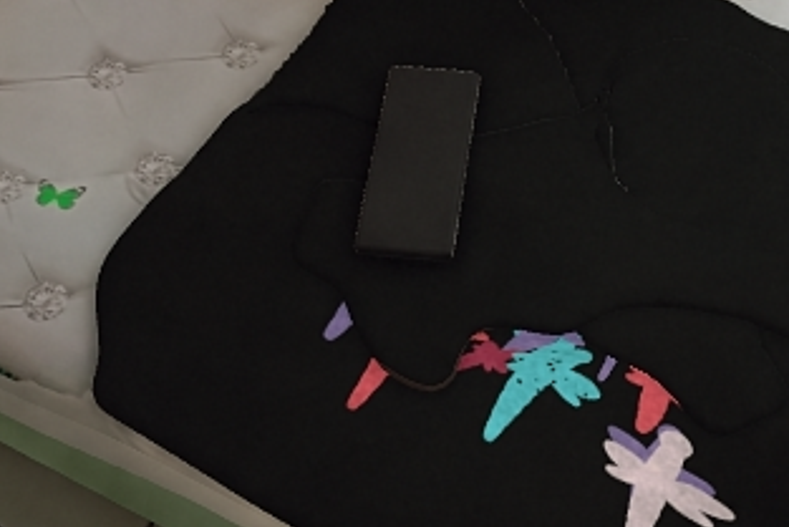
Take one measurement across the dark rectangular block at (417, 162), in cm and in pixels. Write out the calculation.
Physical size: about 7.1 cm
Endpoints: (373, 156), (465, 170)
Size in the image = sqrt((465 - 373)^2 + (170 - 156)^2) = 93 px
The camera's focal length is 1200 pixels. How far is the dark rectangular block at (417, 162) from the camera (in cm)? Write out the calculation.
Depth = focal length * physical size / size in the image = 1200 * 7.1 / 93 = 91.6 cm
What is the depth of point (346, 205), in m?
0.893
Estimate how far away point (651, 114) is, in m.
0.946
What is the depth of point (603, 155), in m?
0.919
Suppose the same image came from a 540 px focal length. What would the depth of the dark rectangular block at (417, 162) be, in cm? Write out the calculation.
Depth = focal length * physical size / size in the image = 540 * 7.1 / 93 = 41.2 cm
